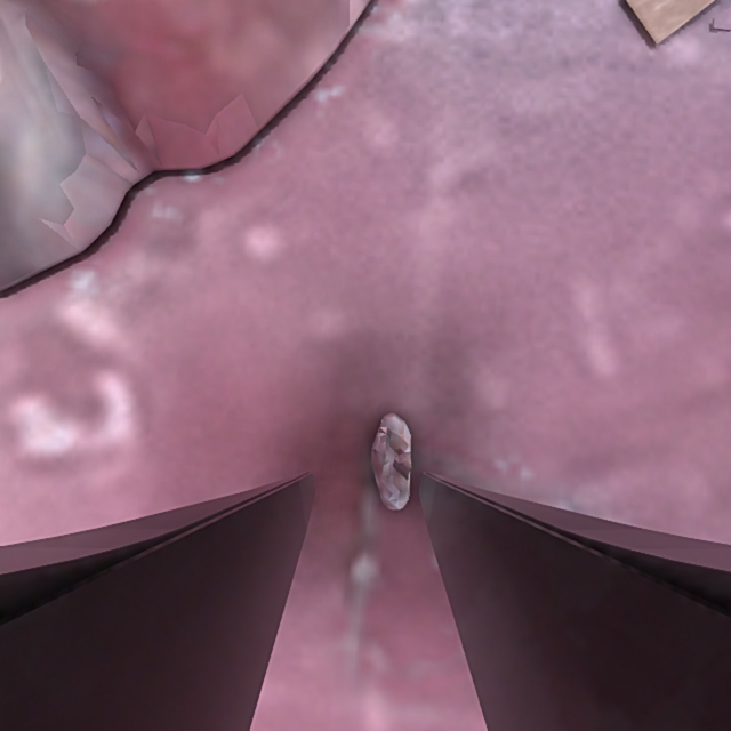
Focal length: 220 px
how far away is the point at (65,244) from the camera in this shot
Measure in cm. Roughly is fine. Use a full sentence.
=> Measured from the camera, the point at (65,244) is 10cm away.
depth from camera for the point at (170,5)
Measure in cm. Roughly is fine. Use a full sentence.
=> The point at (170,5) has a depth from the camera of 9cm.
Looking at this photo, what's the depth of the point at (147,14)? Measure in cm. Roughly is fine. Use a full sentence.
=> Looking through the camera, the point at (147,14) is about 9cm away.
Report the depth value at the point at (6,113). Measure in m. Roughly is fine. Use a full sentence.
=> The estimated depth of the point at (6,113) from the camera is 0.09m.
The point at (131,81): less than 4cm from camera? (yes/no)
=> No.
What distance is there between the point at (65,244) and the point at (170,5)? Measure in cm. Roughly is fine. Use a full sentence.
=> The direct distance between the point at (65,244) and the point at (170,5) works out to 11cm.
